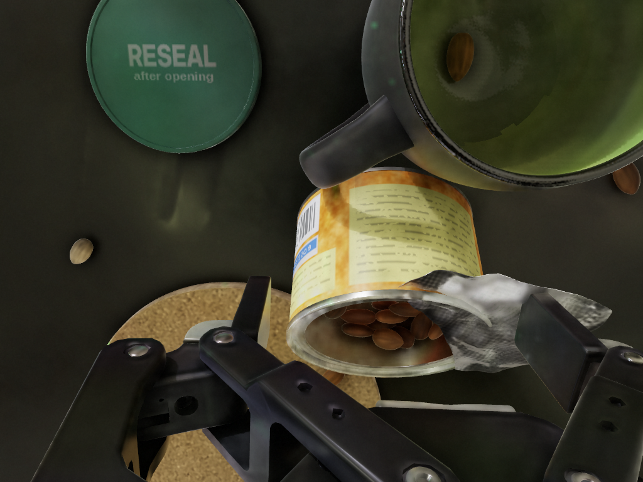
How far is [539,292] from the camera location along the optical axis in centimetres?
15.2

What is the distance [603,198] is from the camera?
9.57 inches

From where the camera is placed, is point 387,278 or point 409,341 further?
point 409,341

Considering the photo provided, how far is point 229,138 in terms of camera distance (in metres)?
0.244

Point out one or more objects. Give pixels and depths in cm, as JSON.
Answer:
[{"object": "nut", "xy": [459, 63], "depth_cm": 21.4}, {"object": "green plastic lid", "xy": [184, 83], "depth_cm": 23.0}, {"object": "spilt almond", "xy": [76, 252], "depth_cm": 25.8}]

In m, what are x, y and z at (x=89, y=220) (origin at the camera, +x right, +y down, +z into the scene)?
(-0.131, -0.012, 0.260)

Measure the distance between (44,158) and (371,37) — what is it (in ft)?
0.643

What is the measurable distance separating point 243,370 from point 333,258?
0.267 ft

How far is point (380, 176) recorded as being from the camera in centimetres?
18.8

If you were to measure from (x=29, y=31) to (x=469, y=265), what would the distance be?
24.3 centimetres

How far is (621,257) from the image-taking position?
251mm

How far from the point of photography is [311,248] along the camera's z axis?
18.7 cm

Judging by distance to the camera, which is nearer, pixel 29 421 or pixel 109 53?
pixel 109 53

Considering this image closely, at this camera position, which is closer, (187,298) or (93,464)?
(93,464)

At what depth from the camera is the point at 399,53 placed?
5.10 inches

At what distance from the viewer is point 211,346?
0.106m

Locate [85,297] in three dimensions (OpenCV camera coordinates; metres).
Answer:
(-0.140, 0.034, 0.273)

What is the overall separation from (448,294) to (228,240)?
0.141 m
